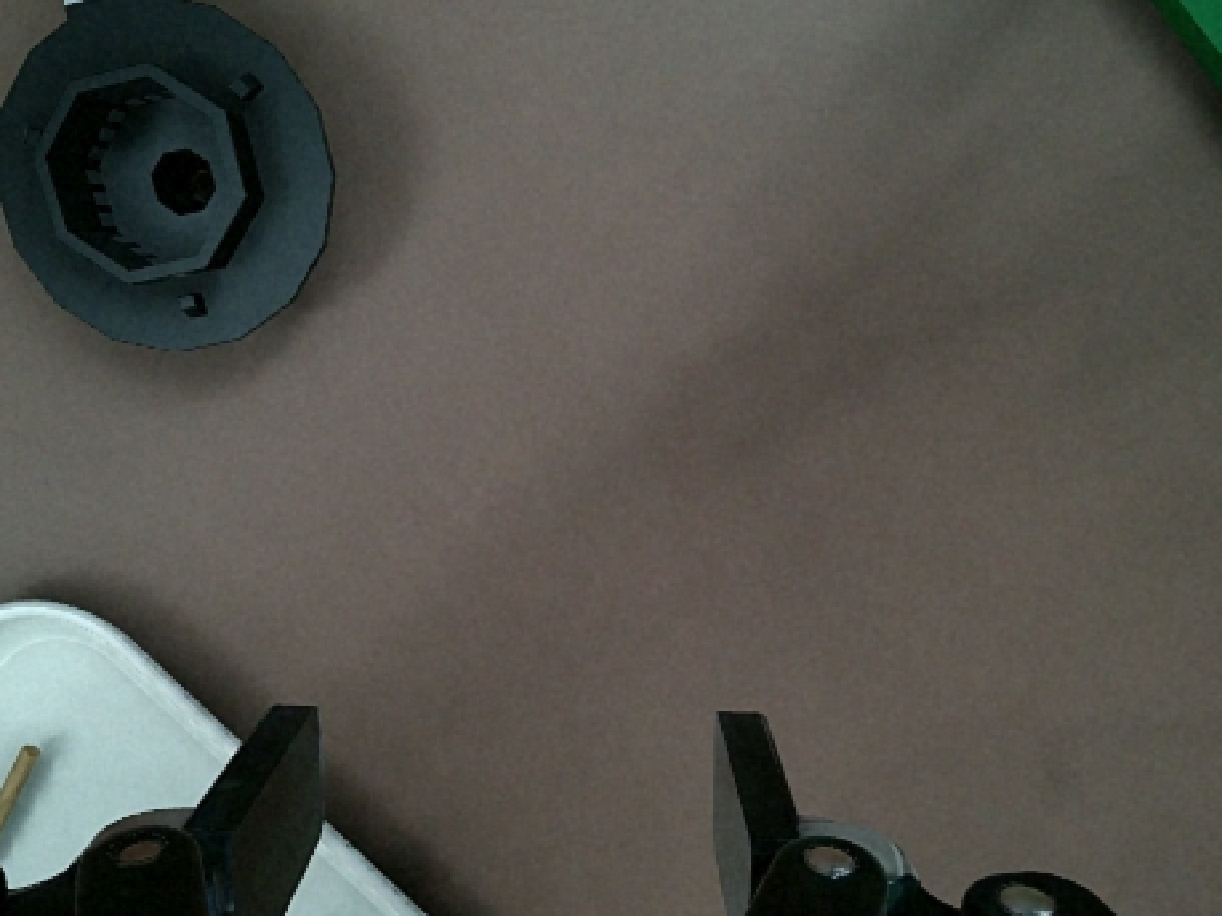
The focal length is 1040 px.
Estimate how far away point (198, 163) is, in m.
0.27
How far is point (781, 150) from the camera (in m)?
0.26
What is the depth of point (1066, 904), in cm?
10.2
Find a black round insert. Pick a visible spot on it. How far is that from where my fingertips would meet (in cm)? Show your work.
Where the fingertips would meet: at (525, 761), depth ≈ 16.0 cm
Black round insert: at (107, 209), depth ≈ 25.4 cm
Forward = object depth - fingertip depth = 25.4 - 16.0 = 9.4 cm
Right of the fingertips ≈ -10.6 cm
Down from the fingertips ≈ -10.8 cm
Total distance = √(forward² + right² + down²) = √(9.4² + (-10.6)² + (-10.8)²) = 17.8 cm
